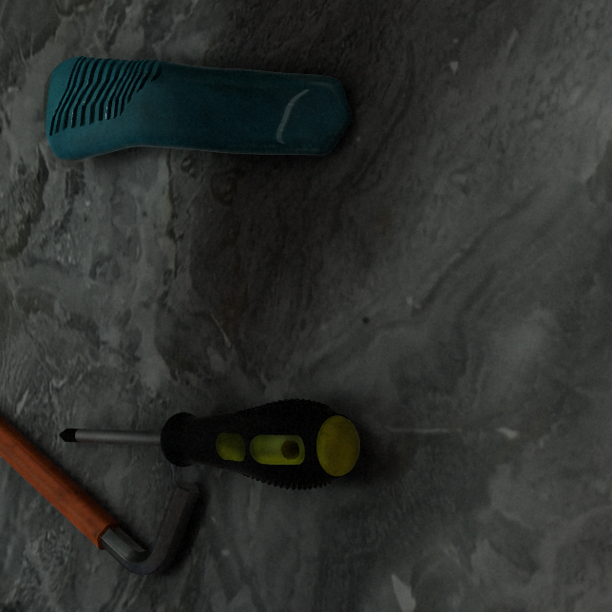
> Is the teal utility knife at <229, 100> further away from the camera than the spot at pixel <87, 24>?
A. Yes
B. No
B
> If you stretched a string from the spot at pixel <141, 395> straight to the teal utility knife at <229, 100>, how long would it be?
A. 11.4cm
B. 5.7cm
A
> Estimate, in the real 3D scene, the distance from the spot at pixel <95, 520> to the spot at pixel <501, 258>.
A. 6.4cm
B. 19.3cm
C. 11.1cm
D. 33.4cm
B
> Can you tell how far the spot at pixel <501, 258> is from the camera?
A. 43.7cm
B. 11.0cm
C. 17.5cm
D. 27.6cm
A
